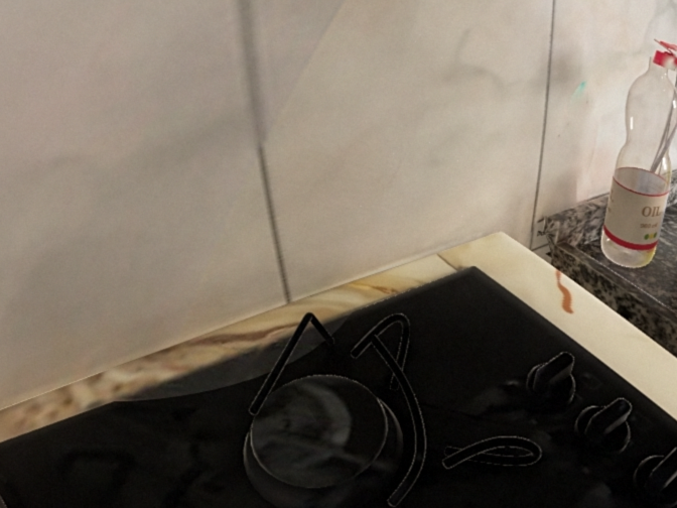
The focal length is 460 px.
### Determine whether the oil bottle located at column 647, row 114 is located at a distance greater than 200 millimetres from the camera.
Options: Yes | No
Yes

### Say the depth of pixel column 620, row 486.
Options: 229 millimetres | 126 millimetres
229 millimetres

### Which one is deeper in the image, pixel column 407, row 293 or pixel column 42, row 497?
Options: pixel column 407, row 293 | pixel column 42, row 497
pixel column 407, row 293

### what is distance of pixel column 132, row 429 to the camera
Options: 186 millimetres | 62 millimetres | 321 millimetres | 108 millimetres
321 millimetres

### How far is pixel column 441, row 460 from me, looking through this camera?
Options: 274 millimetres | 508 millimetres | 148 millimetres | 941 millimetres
274 millimetres

